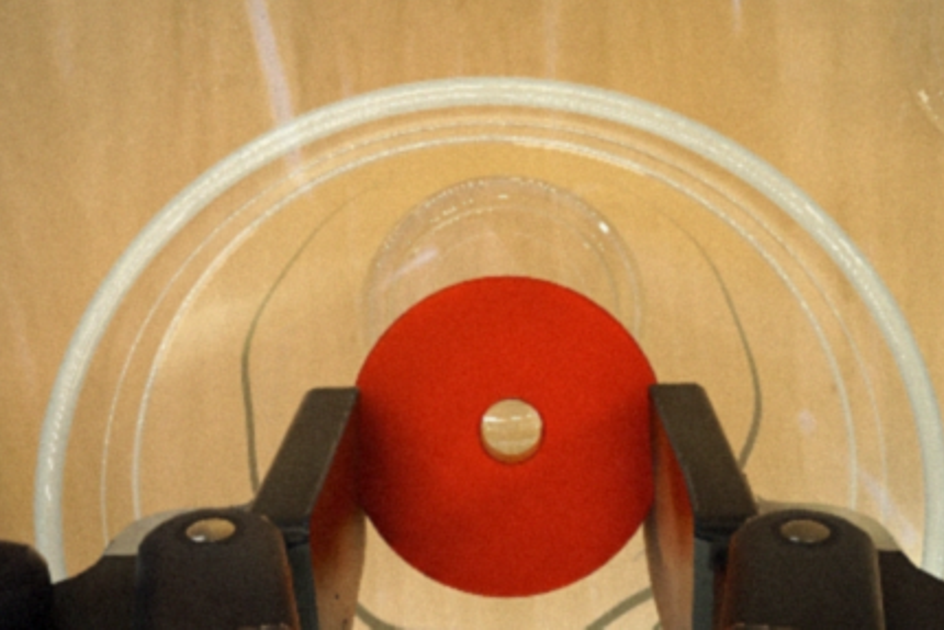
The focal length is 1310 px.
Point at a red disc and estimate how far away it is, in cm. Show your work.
Position in the image: (558, 484)
Endpoints: (507, 274), (507, 597)
Span in the image = 597 - 274 = 323 px
Actual span: about 3.7 cm
Distance from the camera = focal length * actual span / span in the image = 1310 * 3.7 / 323 = 15.0 cm
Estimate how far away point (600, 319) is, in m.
0.15
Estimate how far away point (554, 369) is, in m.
0.15
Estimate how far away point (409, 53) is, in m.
0.23
